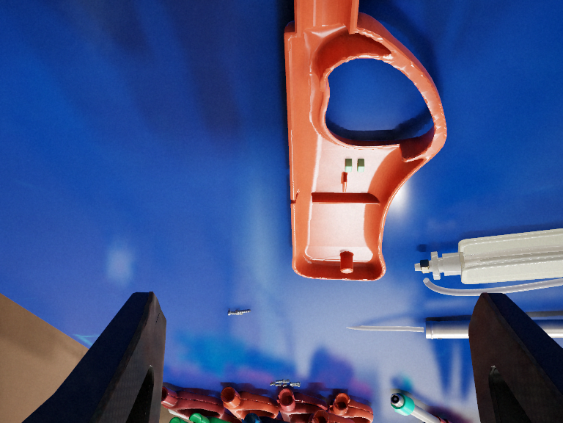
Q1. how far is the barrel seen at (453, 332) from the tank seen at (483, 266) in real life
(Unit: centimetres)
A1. 9.6 cm

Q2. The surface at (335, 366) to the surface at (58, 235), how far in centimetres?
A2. 23.3 cm

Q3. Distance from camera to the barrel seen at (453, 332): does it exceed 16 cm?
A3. Yep

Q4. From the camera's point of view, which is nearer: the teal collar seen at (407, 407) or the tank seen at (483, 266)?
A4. The tank

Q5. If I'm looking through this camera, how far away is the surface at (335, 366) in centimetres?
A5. 39.9 cm

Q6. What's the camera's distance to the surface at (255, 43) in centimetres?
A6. 13.1 cm

